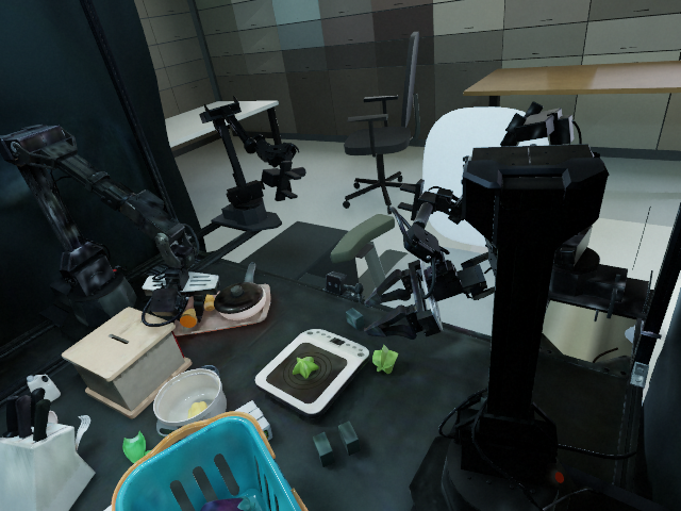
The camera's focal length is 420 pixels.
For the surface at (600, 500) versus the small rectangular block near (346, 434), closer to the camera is the surface at (600, 500).
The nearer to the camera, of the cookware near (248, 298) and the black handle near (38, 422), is the black handle.
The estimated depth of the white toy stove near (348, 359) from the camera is 0.768 metres.
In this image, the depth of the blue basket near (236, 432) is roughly 0.575 metres.
